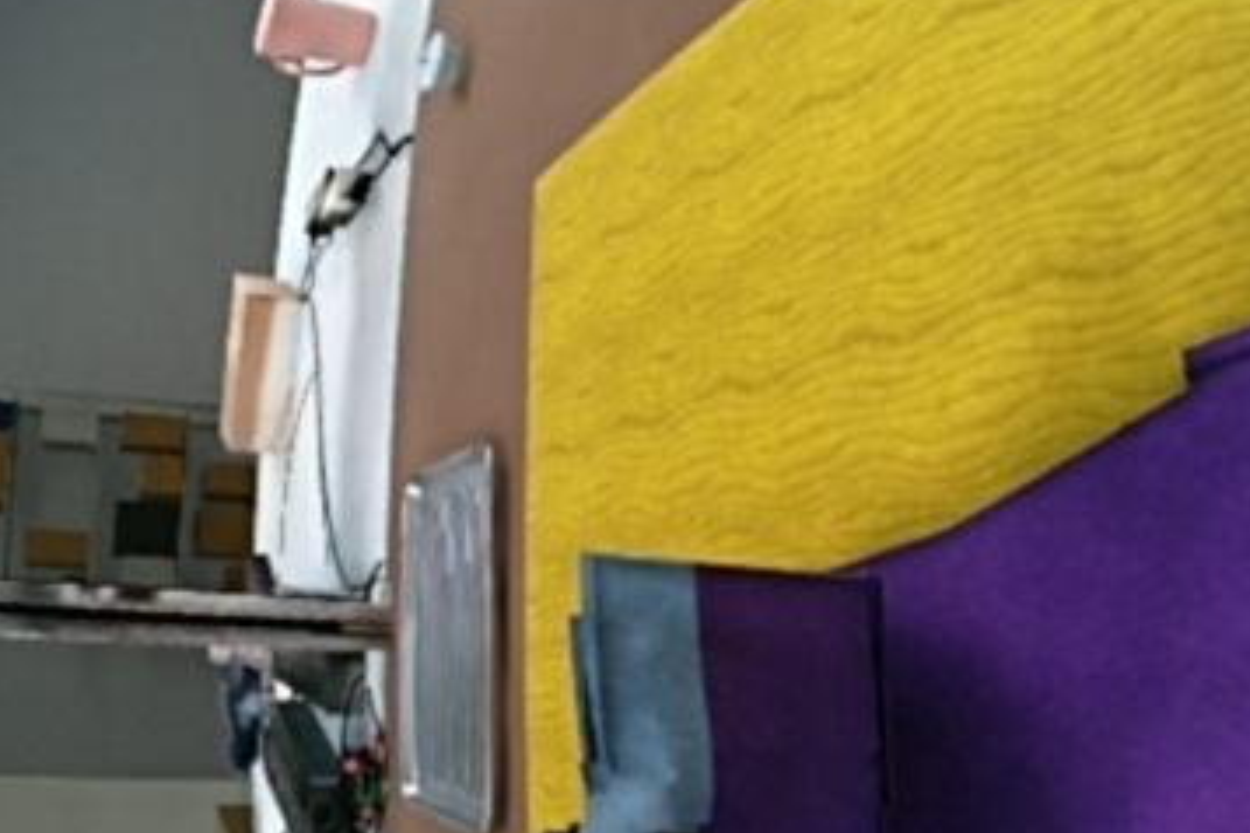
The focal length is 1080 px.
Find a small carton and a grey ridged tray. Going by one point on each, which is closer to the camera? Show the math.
Small carton: pixel (267, 306), depth ~ 130.5 cm
Grey ridged tray: pixel (435, 649), depth ~ 76.9 cm
Depths: 76.9 < 130.5
Answer: grey ridged tray
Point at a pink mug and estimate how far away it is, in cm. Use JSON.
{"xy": [348, 36], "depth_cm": 114.9}
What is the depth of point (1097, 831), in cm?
20.0
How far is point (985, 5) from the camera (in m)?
0.25
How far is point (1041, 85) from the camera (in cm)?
23.6
